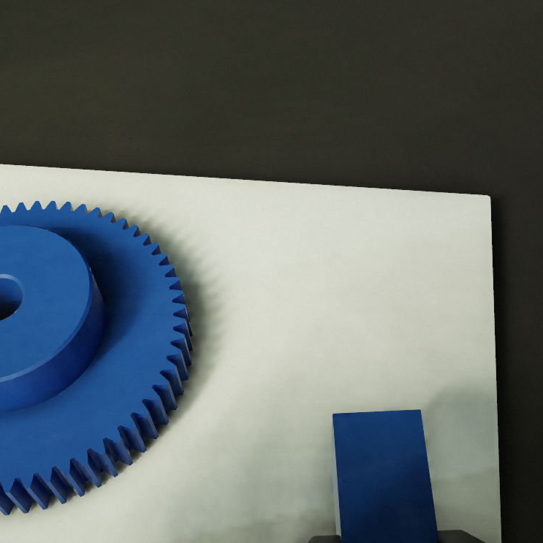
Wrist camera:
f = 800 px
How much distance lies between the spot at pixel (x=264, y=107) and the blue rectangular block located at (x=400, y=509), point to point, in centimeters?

12.6cm

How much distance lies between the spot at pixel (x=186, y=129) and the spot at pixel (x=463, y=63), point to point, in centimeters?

7.4cm

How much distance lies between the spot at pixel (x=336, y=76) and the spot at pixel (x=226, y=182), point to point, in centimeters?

4.9cm

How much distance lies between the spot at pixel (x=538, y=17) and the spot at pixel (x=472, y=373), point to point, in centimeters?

11.8cm

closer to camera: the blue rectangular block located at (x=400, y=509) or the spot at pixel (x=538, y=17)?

the blue rectangular block located at (x=400, y=509)

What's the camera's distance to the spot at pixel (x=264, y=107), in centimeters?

20.2cm

